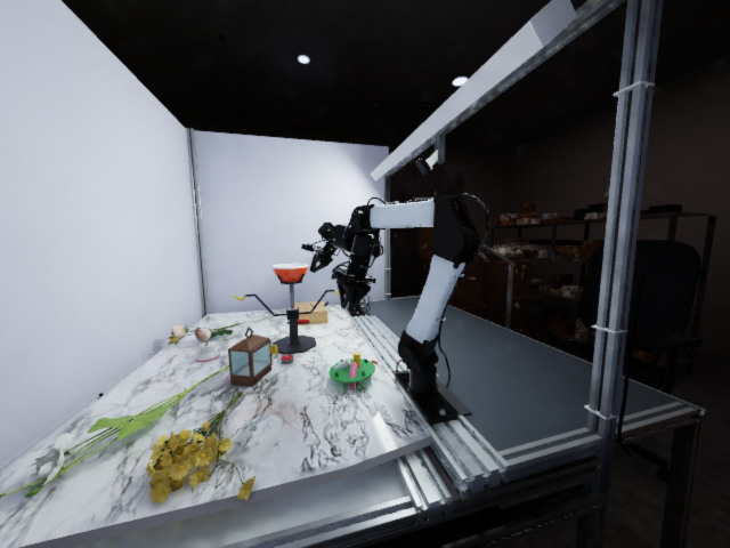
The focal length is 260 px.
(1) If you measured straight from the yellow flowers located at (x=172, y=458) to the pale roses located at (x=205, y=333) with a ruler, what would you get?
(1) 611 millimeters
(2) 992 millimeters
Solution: 1
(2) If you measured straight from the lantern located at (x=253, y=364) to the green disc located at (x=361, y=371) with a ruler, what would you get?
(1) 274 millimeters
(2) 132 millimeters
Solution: 1
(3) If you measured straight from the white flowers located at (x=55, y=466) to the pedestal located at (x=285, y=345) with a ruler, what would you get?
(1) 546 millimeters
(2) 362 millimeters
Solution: 1
